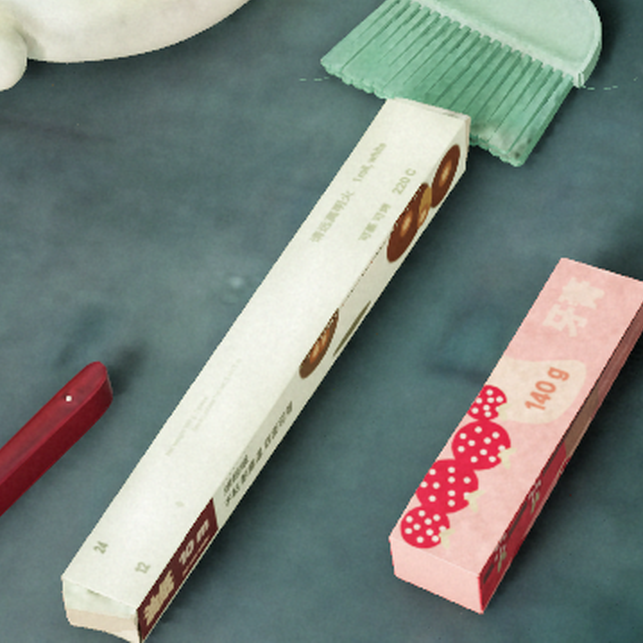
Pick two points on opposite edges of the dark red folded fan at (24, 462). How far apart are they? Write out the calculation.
Physical size ≈ 2.4 cm
Opposite edges: (5, 443), (40, 477)
Size in the image = sqrt((40 - 5)^2 + (477 - 443)^2) = 49 px
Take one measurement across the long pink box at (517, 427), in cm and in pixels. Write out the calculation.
Physical size ≈ 5.4 cm
Opposite edges: (474, 403), (571, 457)
Size in the image = sqrt((571 - 474)^2 + (457 - 403)^2) = 111 px
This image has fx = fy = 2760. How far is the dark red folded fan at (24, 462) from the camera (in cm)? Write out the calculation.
Distance = focal length * physical size / size in the image = 2760 * 2.4 / 49 = 135.2 cm
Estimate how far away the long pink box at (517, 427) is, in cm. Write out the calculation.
Distance = focal length * physical size / size in the image = 2760 * 5.4 / 111 = 134.3 cm
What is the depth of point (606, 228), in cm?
139.5
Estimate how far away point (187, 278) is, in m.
1.386
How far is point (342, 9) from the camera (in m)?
1.490
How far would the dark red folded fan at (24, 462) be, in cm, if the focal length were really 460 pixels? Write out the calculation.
Distance = focal length * physical size / size in the image = 460 * 2.4 / 49 = 22.5 cm
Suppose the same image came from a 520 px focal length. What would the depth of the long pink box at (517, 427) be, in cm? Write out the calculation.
Distance = focal length * physical size / size in the image = 520 * 5.4 / 111 = 25.3 cm
